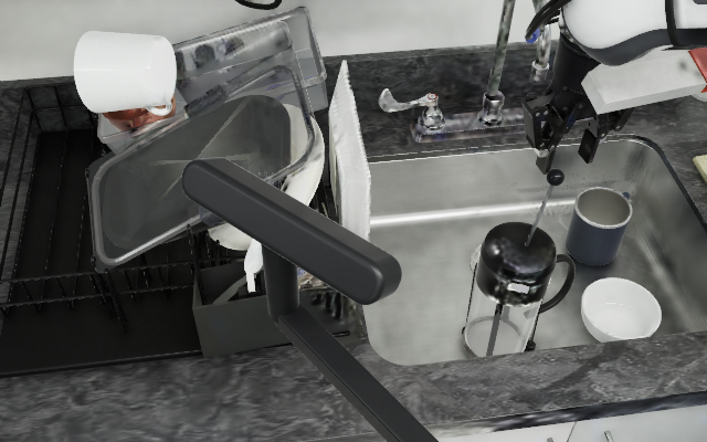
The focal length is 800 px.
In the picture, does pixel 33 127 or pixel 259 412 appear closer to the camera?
pixel 259 412

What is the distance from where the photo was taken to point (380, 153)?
1.29 meters

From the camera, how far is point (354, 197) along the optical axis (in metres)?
1.01

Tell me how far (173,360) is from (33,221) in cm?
32.8

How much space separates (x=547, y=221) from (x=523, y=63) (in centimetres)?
27.4

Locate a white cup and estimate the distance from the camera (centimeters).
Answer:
[130,85], 105.8 centimeters

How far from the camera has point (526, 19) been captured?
129.9 centimetres

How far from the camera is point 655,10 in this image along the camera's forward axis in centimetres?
58.9

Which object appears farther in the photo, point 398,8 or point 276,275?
point 398,8

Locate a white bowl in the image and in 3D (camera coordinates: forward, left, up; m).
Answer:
(602,300), at (1.254, -0.391, -0.124)

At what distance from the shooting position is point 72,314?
104.6cm

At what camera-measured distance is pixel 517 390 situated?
0.99m

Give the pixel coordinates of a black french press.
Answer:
(497, 313)

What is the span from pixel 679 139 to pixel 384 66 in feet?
1.65

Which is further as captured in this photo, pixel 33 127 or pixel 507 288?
pixel 33 127

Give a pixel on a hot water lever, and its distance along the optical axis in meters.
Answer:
[429,101], 1.277 meters

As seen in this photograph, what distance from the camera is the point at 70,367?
0.99 metres

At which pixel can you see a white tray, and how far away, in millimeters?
(357, 216), 1036 millimeters

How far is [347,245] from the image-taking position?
518mm

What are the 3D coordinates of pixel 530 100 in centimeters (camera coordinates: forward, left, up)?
(84.6, -18.8, 12.8)

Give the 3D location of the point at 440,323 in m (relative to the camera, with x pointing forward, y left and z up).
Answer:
(1.239, -0.134, -0.158)

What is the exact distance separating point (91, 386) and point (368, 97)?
647 millimetres
